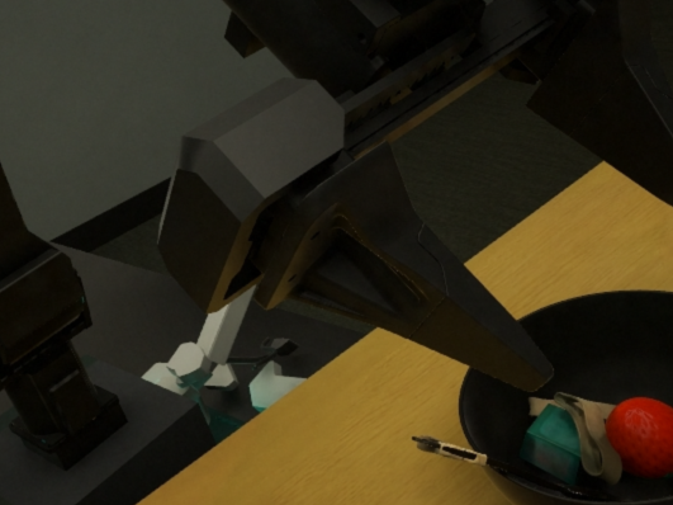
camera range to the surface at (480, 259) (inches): 30.6
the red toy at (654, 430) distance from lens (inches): 19.8
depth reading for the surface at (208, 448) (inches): 28.8
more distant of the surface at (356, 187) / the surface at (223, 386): surface at (223, 386)
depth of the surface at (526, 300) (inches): 27.9
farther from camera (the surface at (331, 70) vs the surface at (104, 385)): surface at (104, 385)
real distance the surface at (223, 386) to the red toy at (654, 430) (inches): 19.8
